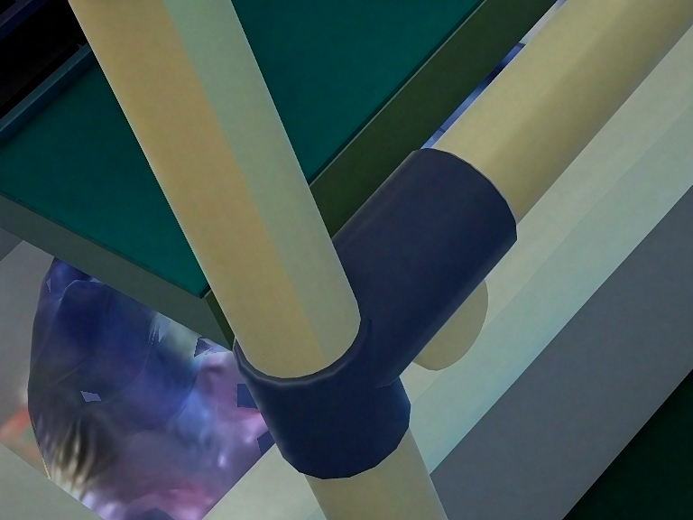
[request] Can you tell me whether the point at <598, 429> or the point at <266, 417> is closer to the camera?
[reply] The point at <266, 417>, by the look of it.
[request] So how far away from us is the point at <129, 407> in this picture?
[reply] 85.7cm, roughly.
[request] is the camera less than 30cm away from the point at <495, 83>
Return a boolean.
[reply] False
